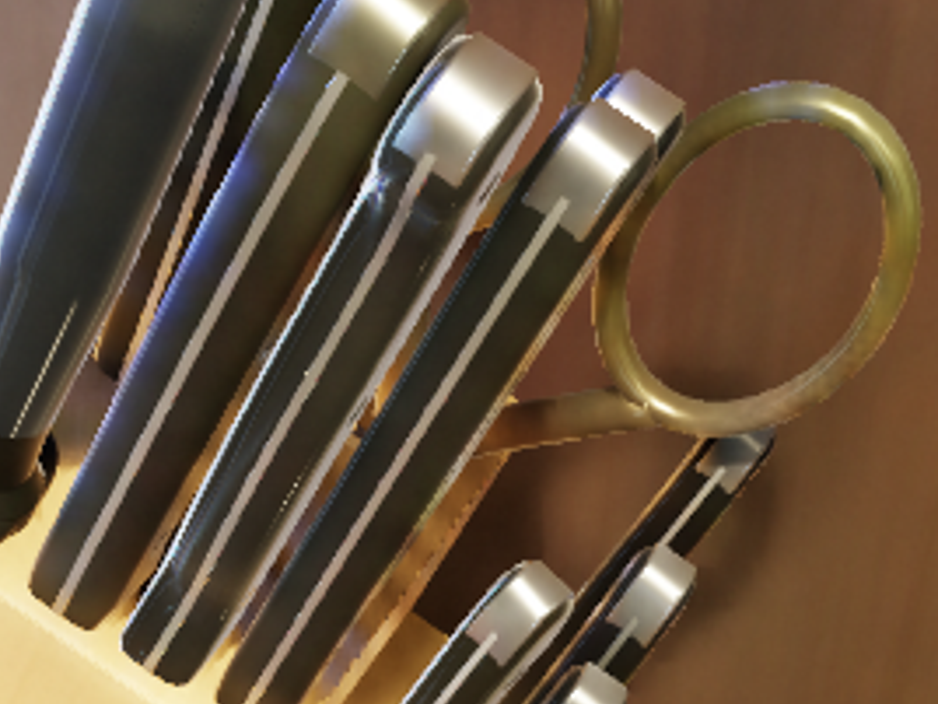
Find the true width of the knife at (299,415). 0.015 meters
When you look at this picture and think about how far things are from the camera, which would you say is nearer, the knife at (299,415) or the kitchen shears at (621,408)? The knife
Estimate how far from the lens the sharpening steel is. 0.309 meters
